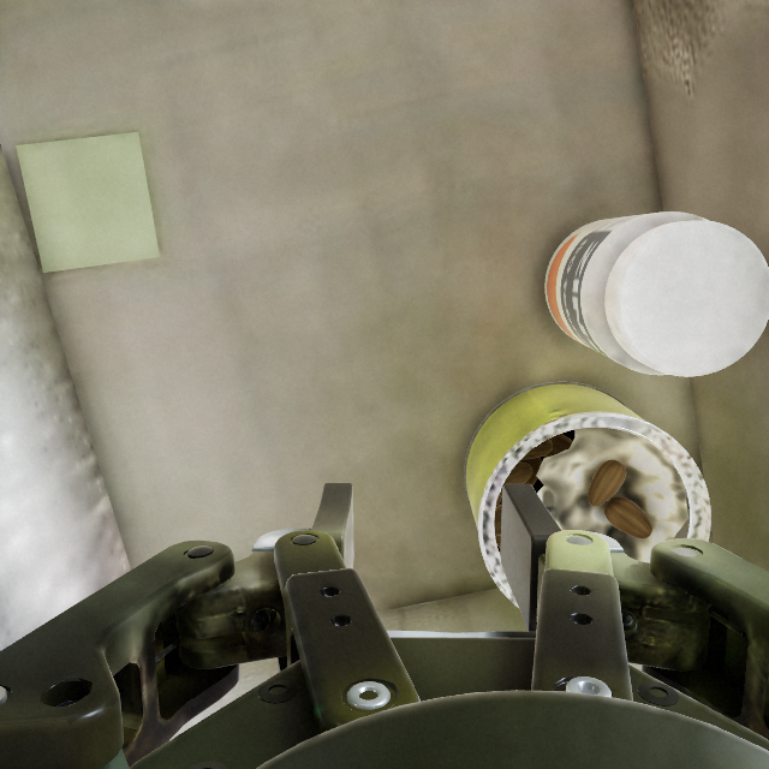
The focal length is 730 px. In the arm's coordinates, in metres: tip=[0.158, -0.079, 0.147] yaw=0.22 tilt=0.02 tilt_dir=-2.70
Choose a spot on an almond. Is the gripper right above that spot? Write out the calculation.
Almond: pixel (597, 493)
Going straight down, the gripper lands at: (415, 406)
Offset right in the picture ≈ 0.069 m
Offset up in the picture ≈ -0.025 m
Picture right, in the arm's axes = (cos(yaw), sin(yaw)) = (cos(0.22), sin(0.22)) = (0.976, 0.218)
Picture up, in the arm's axes = (-sin(yaw), cos(yaw)) = (-0.218, 0.976)
Move = offset right × picture right + offset up × picture up = 0.069 × (0.976, 0.218) + (-0.025) × (-0.218, 0.976) = (0.073, -0.009) m
Target = tip + move = (0.158, -0.079) + (0.073, -0.009) = (0.231, -0.088) m
Length of the move = √(0.073² + (-0.009)²) = 0.074 m
Lined up (within 0.02 m)? 0.074 ≥ 0.02, so no
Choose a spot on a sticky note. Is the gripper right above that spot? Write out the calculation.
Sticky note: pixel (97, 173)
Going straight down, the gripper lands at: (415, 406)
Offset right in the picture ≈ -0.133 m
Offset up in the picture ≈ 0.098 m
Picture right, in the arm's axes = (cos(yaw), sin(yaw)) = (cos(0.22), sin(0.22)) = (0.976, 0.218)
Picture up, in the arm's axes = (-sin(yaw), cos(yaw)) = (-0.218, 0.976)
Move = offset right × picture right + offset up × picture up = -0.133 × (0.976, 0.218) + 0.098 × (-0.218, 0.976) = (-0.151, 0.067) m
Target = tip + move = (0.158, -0.079) + (-0.151, 0.067) = (0.007, -0.012) m
Length of the move = √((-0.151)² + 0.067²) = 0.165 m
Lined up (within 0.02 m)? 0.165 ≥ 0.02, so no
